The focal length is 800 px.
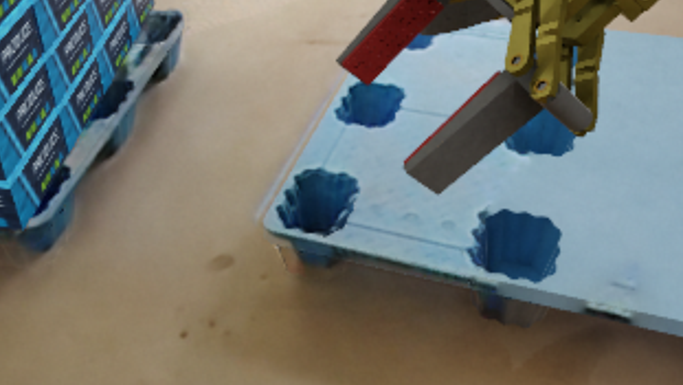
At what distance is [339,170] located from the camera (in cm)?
190.9

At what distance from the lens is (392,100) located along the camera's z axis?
7.305 feet

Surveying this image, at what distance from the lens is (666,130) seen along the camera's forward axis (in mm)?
2038

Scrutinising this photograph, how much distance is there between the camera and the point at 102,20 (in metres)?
2.131

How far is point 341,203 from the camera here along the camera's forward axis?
1.915m

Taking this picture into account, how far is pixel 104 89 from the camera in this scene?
7.123ft
